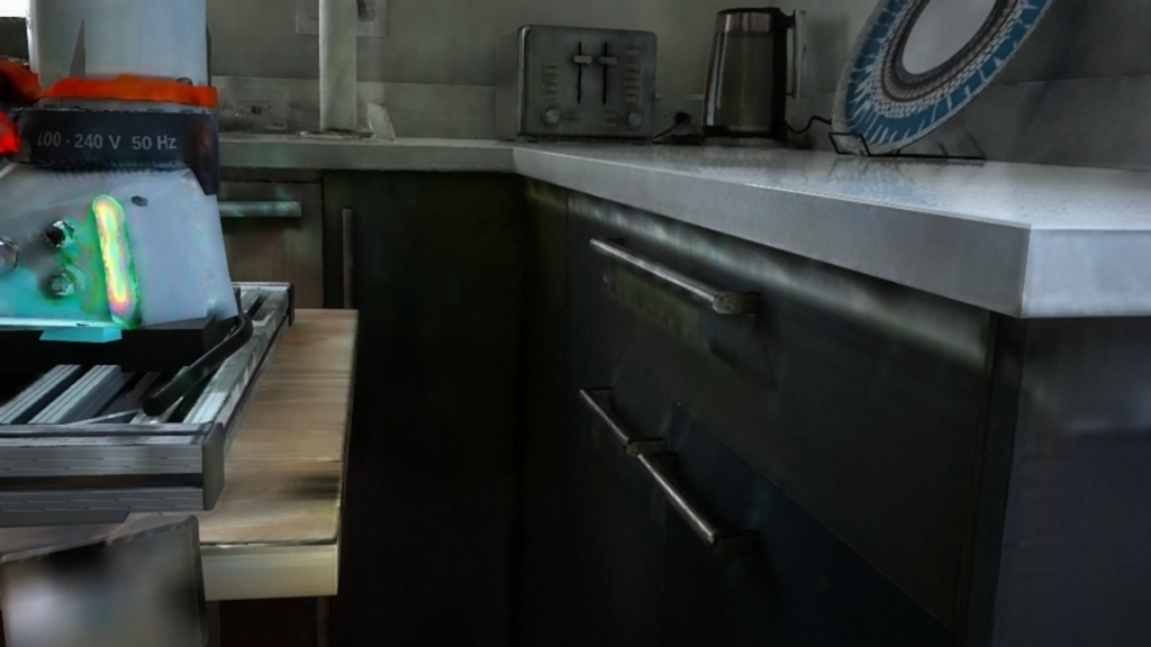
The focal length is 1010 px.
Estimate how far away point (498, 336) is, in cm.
149.9
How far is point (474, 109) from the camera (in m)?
2.039
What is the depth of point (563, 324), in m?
1.226
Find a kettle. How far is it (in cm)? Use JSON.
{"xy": [748, 82], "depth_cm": 185.9}
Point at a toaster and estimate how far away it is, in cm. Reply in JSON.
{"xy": [571, 75], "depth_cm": 177.2}
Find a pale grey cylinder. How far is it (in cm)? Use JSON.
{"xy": [336, 105], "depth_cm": 168.1}
